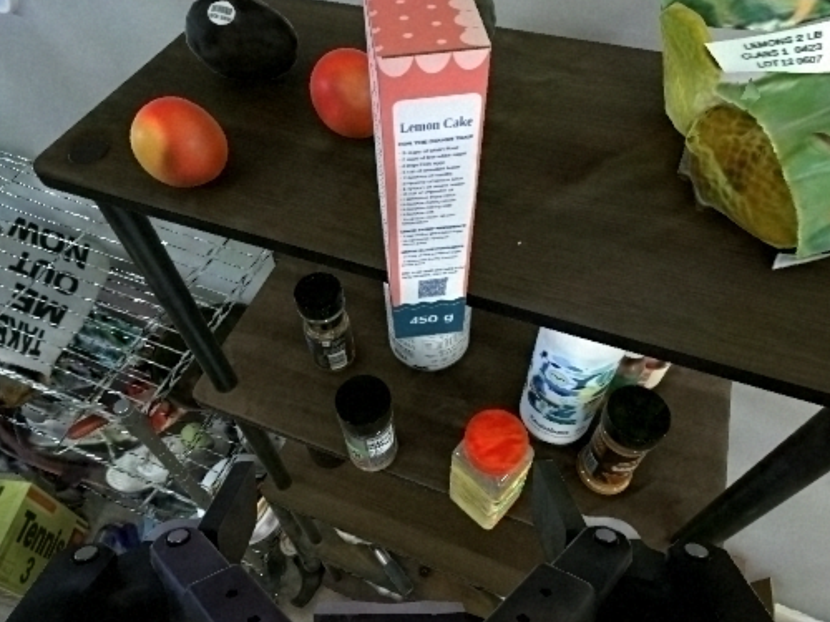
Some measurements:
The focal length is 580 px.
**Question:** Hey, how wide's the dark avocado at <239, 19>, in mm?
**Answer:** ~86 millimeters

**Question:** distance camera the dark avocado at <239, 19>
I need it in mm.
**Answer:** ~424 millimeters

